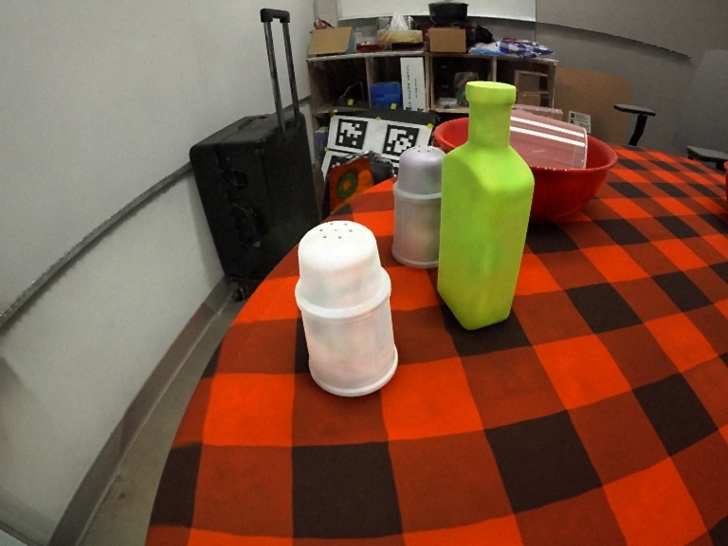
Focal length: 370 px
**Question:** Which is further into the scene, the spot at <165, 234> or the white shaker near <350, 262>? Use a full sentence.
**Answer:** Comparing the white shaker near <350, 262> and the spot at <165, 234>, the more distant object is the spot at <165, 234>.

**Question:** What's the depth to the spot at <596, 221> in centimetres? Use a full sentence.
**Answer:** The spot at <596, 221> sits 27.1 cm from the camera.

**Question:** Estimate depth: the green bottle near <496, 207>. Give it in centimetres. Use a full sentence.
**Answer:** Judging by eye, the green bottle near <496, 207> is 14.2 cm from the camera.

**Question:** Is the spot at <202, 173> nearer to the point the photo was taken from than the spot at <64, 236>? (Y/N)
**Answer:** N

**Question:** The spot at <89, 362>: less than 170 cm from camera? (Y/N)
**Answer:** Y

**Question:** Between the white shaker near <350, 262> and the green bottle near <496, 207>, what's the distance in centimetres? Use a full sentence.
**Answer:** The distance of the white shaker near <350, 262> from the green bottle near <496, 207> is about 6.6 cm.

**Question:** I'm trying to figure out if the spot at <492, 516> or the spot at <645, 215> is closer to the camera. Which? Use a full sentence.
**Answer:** The spot at <492, 516> and the spot at <645, 215> differ in depth, and the closer of them is the spot at <492, 516>.

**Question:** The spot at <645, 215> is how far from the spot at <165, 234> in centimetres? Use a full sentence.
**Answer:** The spot at <165, 234> and the spot at <645, 215> sit about 116.7 cm from each other.

